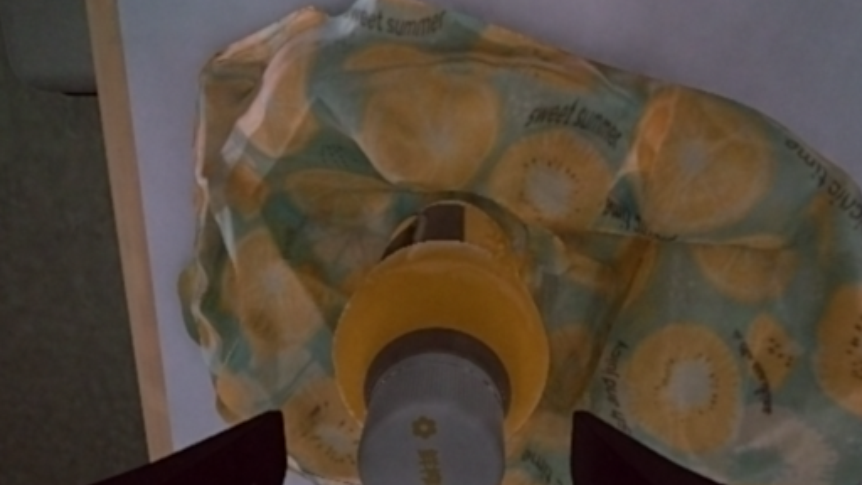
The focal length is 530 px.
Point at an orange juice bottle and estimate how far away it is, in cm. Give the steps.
Location: (418, 288)
Edge pixels: (345, 308), (541, 324)
Size in the image = √((541 − 345)² + (324 − 308)²) = 197 px
Actual size ≈ 5.2 cm
Depth = focal length × actual size / size in the image = 530 × 5.2 / 197 = 14.0 cm
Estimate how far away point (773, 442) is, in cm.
19.1
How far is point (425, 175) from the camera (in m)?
0.164
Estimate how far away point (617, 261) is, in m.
0.237
